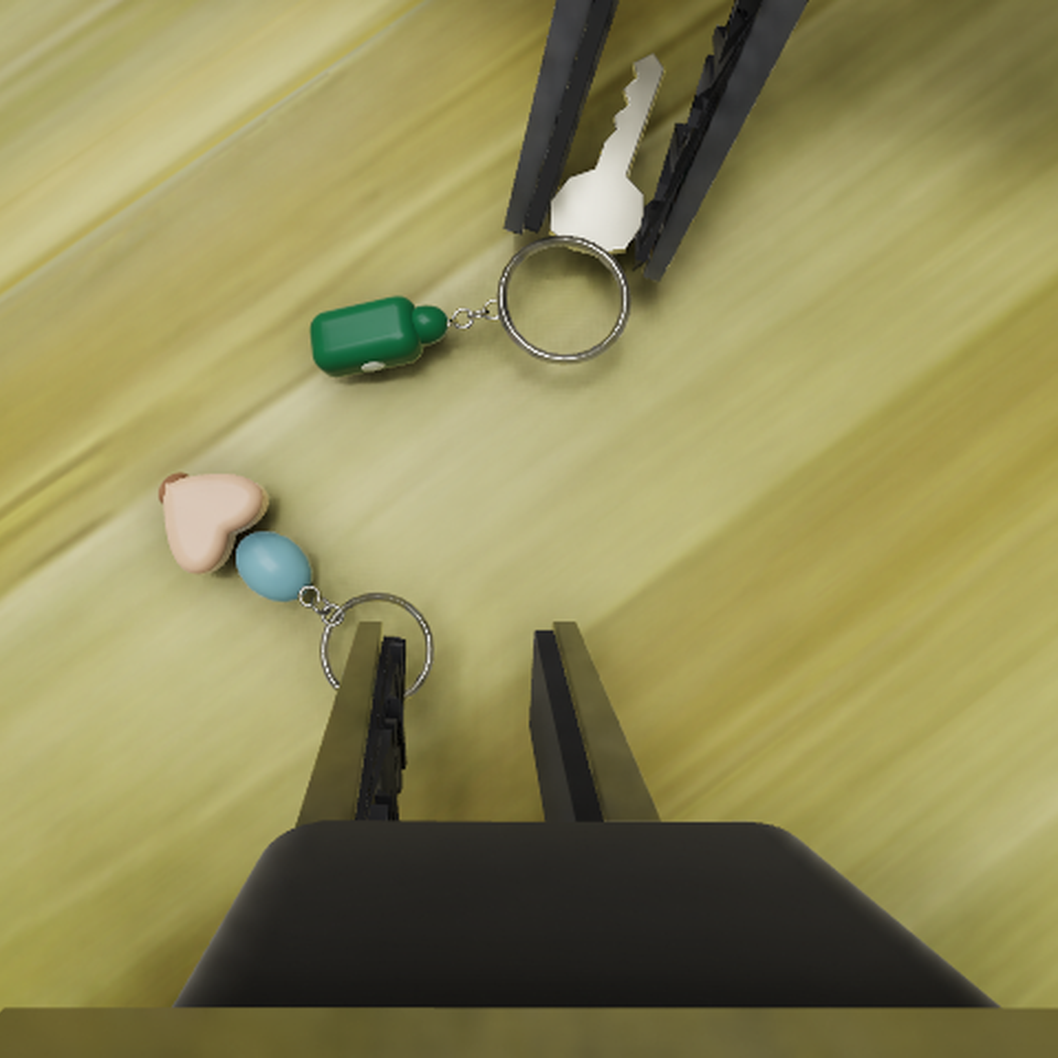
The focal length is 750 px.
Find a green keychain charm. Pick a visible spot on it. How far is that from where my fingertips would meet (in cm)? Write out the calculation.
Where the fingertips would meet: pixel (467, 678), depth: about 12.3 cm
Green keychain charm: pixel (349, 327), depth: about 15.2 cm
Ahead = object depth - fingertip depth = 15.2 - 12.3 = 2.9 cm
Right of the fingertips: about -2.3 cm
Down from the fingertips: about -6.5 cm
Straight-line distance = sqrt(ahead^2 + right^2 + down^2) = sqrt(2.9^2 + (-2.3)^2 + (-6.5)^2) = 7.5 cm
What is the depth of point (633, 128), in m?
0.154
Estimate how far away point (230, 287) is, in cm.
16.5
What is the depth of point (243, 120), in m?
0.168
